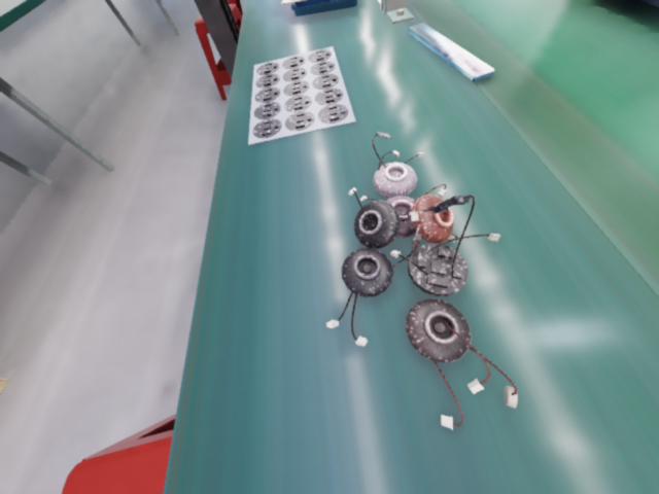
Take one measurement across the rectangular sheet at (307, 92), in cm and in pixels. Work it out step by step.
Actual span ≈ 14.3 cm
Endpoints: (251, 106), (343, 84)
Span in the image = sqrt((343 - 251)^2 + (106 - 84)^2) = 95 px
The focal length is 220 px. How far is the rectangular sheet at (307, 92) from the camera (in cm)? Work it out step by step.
Distance = focal length * actual span / span in the image = 220 * 14.3 / 95 = 33.1 cm
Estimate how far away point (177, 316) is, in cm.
100.5
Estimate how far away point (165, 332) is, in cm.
97.7
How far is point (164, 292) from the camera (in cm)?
107.2
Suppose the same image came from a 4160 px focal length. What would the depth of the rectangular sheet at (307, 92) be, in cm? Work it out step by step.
Distance = focal length * actual span / span in the image = 4160 * 14.3 / 95 = 626.2 cm
